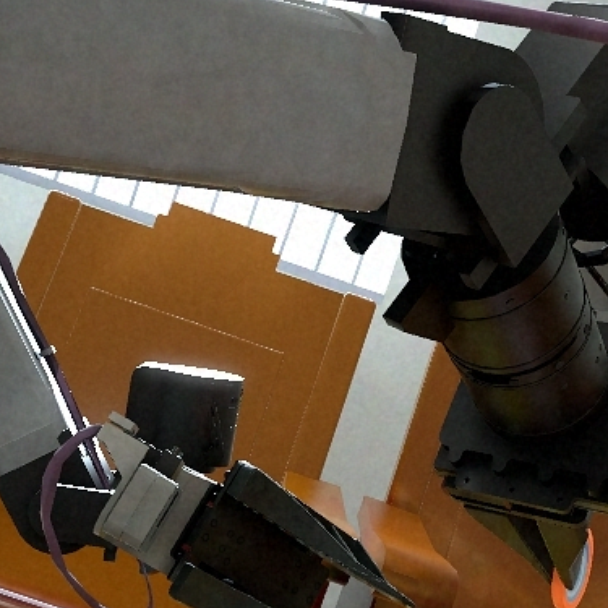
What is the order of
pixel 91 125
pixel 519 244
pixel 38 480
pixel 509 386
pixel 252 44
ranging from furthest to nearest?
1. pixel 38 480
2. pixel 509 386
3. pixel 519 244
4. pixel 252 44
5. pixel 91 125

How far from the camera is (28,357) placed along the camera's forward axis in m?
0.747

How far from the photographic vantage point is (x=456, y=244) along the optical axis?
15.11 inches

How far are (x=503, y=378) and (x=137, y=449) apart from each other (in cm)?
27.2

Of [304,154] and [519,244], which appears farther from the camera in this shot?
[519,244]

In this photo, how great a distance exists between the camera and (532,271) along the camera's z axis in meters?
0.391

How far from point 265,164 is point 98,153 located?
4.9cm

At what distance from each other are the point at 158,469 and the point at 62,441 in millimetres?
119

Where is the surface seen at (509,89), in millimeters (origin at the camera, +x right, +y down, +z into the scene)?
(61, -63, 349)

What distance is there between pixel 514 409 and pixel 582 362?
0.104 feet

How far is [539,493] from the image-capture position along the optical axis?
0.464 m

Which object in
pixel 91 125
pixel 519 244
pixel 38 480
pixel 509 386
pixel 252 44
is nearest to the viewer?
pixel 91 125

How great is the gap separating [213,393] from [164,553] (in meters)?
0.118

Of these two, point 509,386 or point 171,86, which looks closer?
point 171,86

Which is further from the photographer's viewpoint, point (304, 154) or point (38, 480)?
point (38, 480)

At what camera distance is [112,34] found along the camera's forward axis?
0.275 m

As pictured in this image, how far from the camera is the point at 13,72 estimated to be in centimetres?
26.1

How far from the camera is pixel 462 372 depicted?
0.447m

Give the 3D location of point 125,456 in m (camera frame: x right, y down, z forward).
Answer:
(-0.098, 0.084, 0.644)

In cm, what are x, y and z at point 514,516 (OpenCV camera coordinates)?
(8.9, 9.0, 49.0)

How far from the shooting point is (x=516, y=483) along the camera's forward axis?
18.52 inches

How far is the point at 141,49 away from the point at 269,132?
0.144ft

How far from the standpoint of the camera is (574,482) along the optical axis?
1.512 feet
